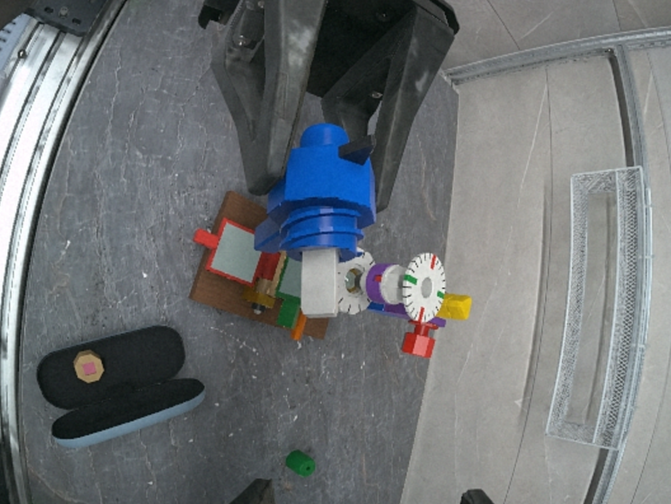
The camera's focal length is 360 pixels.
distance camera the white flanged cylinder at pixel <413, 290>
Approximately 27.1 cm.
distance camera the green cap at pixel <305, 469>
Approximately 46.3 cm.
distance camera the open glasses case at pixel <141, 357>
Approximately 34.6 cm.
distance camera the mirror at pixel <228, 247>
Approximately 38.7 cm.
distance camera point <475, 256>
Approximately 73.7 cm.
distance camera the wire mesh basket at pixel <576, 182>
Approximately 51.4 cm.
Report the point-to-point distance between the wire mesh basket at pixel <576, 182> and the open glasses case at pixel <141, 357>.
Approximately 67.9 cm.
